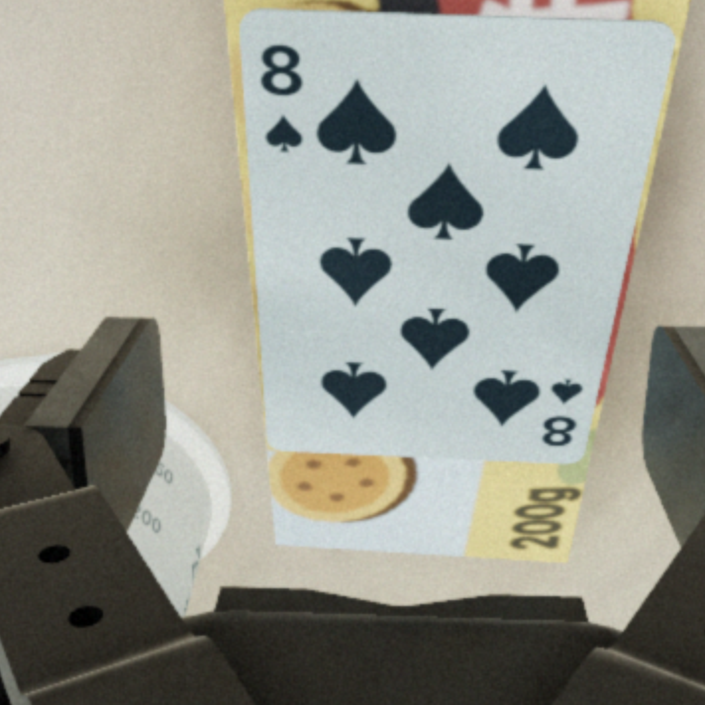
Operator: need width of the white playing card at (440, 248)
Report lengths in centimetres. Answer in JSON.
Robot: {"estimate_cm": 5.7}
